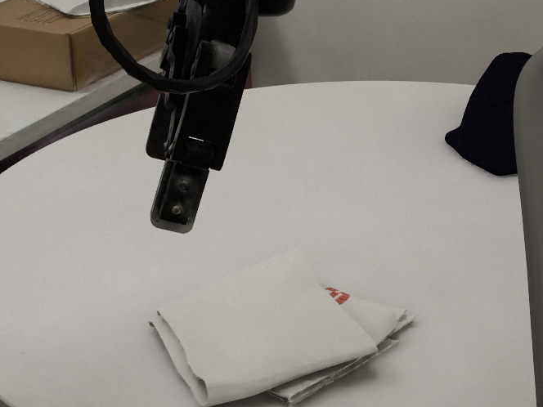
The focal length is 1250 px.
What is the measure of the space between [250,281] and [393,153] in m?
0.403

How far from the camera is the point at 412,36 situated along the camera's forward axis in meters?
1.931

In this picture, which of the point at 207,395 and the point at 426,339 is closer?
the point at 207,395

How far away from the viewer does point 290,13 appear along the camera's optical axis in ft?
6.604

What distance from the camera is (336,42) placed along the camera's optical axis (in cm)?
199.5

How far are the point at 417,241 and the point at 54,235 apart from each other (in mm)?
360

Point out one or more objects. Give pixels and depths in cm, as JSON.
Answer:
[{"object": "white towel", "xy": [302, 319], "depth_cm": 103.0}]

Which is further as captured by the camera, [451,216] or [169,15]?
[169,15]

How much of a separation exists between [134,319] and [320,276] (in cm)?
18.2

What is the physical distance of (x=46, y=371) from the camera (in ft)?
3.343

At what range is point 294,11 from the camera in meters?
2.008

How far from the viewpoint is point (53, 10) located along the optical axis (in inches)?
67.36

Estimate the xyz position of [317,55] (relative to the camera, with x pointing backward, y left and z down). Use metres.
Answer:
(-2.020, -0.075, -0.239)

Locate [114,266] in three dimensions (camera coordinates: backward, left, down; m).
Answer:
(-1.187, 0.148, 0.059)

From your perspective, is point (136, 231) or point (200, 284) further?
point (136, 231)

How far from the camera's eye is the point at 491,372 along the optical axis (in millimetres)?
1010

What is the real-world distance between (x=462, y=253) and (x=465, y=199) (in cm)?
12.9

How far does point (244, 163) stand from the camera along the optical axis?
4.631ft
